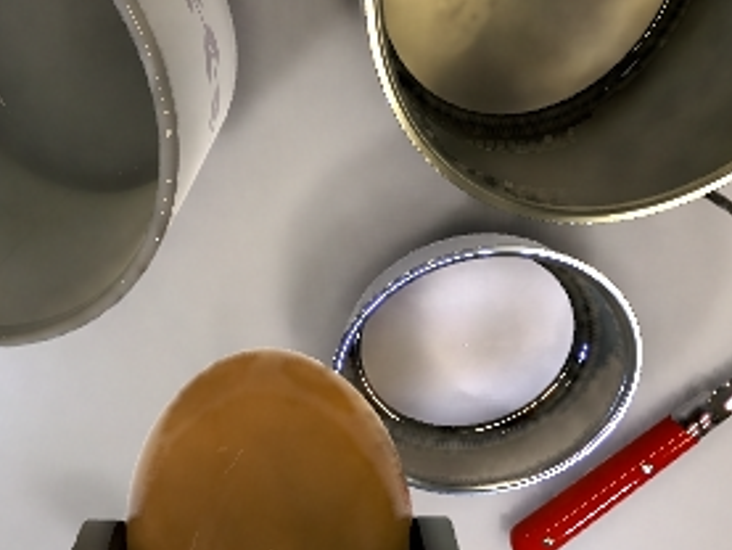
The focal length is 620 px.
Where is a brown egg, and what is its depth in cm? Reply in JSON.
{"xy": [318, 493], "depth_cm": 7.5}
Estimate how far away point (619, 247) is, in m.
0.206
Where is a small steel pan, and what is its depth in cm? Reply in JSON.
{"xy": [532, 350], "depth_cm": 22.7}
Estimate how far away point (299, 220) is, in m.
0.206
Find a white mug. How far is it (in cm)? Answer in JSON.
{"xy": [67, 43], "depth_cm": 17.4}
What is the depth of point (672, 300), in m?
0.215
